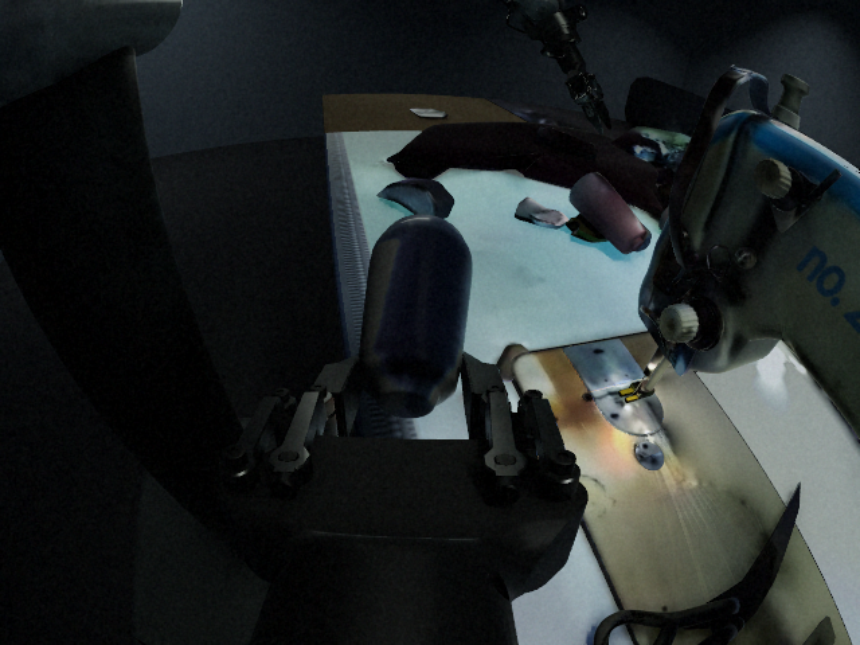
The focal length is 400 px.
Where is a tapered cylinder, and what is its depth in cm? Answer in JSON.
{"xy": [423, 253], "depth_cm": 19.6}
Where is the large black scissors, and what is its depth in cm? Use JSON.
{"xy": [724, 626], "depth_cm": 14.2}
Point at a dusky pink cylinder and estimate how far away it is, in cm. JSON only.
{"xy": [591, 203], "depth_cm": 45.9}
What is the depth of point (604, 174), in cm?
63.9
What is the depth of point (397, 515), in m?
0.08
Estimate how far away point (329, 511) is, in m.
0.08
